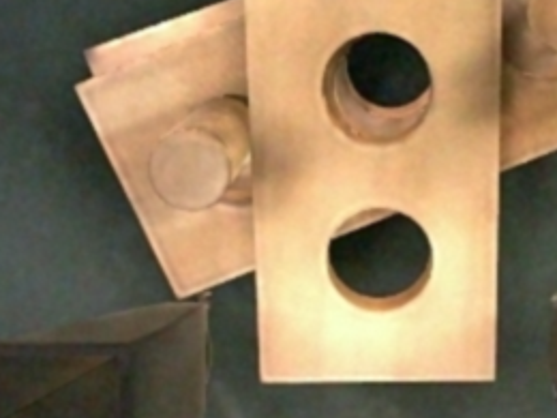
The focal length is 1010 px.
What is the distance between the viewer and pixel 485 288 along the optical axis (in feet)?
0.384

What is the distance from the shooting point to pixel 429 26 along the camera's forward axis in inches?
4.37

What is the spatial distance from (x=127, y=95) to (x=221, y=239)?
2.0cm

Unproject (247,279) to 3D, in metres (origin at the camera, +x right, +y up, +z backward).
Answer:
(-0.004, -0.010, -0.141)

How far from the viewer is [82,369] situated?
80 millimetres

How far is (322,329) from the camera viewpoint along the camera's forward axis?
120 mm

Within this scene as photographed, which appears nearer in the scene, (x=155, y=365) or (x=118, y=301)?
(x=155, y=365)

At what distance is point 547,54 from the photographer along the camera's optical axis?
0.396 feet

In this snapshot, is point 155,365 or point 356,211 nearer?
point 155,365

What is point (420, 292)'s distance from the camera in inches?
4.63

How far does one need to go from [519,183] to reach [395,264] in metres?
0.020

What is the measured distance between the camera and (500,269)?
5.41 inches

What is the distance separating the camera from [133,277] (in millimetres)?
142

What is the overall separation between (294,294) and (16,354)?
41 millimetres

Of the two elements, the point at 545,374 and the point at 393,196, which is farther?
the point at 545,374

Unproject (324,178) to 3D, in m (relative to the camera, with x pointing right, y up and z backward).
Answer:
(0.005, 0.003, -0.116)

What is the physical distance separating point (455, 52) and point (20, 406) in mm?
64
